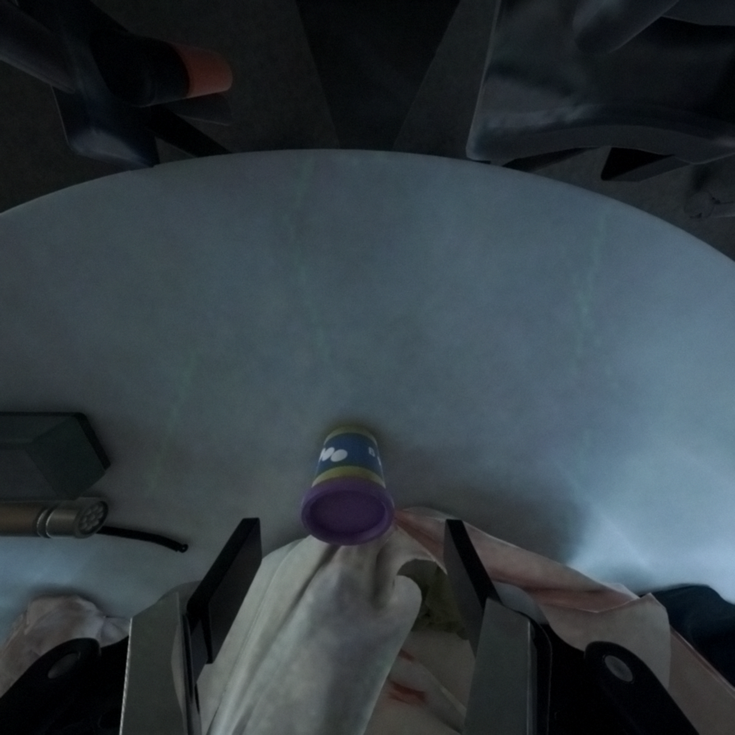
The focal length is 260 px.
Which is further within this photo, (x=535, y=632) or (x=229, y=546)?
(x=229, y=546)

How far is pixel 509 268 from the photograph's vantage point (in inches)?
5.33

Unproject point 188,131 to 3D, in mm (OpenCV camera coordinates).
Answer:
(-92, -122, 134)

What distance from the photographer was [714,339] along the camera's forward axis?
15.5cm

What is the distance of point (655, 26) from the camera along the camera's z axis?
0.070 m

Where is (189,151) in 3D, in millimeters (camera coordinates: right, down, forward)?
(-92, -113, 135)

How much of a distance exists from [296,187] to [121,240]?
0.090 meters

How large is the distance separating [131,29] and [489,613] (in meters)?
1.133

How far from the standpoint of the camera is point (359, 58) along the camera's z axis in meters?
0.180

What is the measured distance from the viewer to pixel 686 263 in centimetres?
13.6

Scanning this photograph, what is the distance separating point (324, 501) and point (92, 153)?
173 mm

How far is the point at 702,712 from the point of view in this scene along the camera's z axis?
0.188m

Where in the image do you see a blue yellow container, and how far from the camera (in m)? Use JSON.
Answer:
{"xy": [362, 451], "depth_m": 0.157}

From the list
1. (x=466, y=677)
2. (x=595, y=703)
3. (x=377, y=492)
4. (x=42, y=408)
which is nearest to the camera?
(x=595, y=703)

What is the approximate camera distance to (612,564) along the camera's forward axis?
259mm

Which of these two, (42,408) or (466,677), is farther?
(466,677)

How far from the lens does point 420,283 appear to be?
13.8 cm

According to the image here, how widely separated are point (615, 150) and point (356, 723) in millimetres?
256
